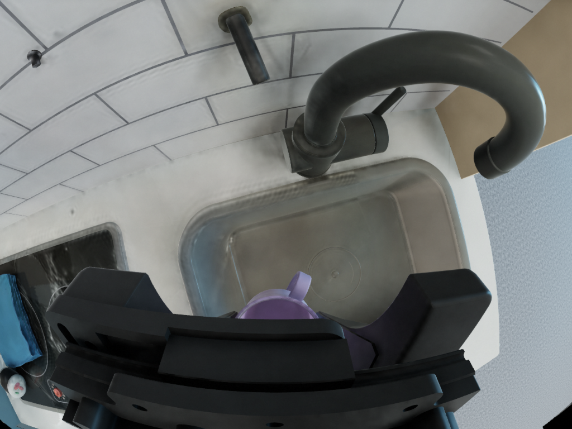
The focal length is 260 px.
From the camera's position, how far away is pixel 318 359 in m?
0.035

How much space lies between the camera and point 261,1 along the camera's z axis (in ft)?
0.249

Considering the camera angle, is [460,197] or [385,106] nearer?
[385,106]

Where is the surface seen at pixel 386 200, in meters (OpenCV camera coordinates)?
(0.108, -0.015, 0.269)

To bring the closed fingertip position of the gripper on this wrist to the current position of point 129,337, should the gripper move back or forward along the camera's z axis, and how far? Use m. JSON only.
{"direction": "back", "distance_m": 0.119}

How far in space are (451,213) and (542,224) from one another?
1.360 metres

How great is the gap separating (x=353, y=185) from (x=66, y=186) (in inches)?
9.68

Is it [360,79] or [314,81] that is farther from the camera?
[314,81]

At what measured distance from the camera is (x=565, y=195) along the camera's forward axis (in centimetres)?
91.8

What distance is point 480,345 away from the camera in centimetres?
19.2

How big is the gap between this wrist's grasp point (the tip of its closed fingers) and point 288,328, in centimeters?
12.5

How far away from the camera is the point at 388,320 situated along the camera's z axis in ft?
0.199

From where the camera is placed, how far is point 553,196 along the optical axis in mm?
910

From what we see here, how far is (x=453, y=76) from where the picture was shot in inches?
2.57

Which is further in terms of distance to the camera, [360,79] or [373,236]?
[373,236]

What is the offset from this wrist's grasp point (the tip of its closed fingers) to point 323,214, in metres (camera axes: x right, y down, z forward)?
(0.044, -0.064, 0.110)

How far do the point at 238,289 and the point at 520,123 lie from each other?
0.250 meters

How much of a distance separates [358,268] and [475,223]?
0.420 ft

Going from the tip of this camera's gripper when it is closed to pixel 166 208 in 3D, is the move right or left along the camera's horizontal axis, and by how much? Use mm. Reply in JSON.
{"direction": "left", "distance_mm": 90}

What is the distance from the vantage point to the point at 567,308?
84.2 cm

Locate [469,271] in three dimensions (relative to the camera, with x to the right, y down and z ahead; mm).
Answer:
(44, 14, 51)

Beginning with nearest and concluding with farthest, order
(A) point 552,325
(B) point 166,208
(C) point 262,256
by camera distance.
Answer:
(B) point 166,208 → (C) point 262,256 → (A) point 552,325

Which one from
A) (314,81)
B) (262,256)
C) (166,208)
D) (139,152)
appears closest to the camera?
(314,81)

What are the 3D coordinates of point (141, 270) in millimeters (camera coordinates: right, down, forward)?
(-119, 46, 190)

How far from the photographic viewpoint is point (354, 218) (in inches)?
10.44

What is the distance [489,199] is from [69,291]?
124.3 centimetres

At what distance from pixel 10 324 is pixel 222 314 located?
0.266 meters
